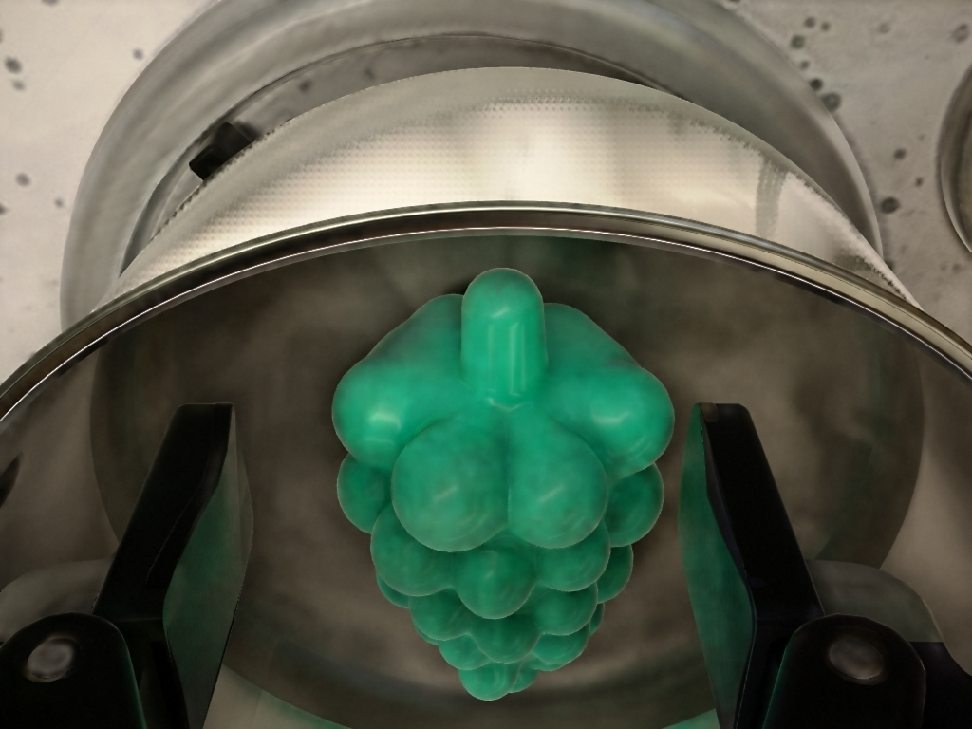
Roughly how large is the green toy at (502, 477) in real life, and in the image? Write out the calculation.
Actual size: about 4.4 cm
Endpoints: (378, 586), (635, 361)
Size in pixels = sqrt((635 - 378)^2 + (586 - 361)^2) = 342 px
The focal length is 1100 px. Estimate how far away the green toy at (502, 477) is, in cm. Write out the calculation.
Distance = focal length * actual size / size in pixels = 1100 * 4.4 / 342 = 14.2 cm
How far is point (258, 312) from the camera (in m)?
0.162
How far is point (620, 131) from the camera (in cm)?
11.4
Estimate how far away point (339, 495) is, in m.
0.149
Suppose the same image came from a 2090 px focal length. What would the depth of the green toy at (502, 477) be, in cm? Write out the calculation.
Distance = focal length * actual size / size in pixels = 2090 * 4.4 / 342 = 26.9 cm
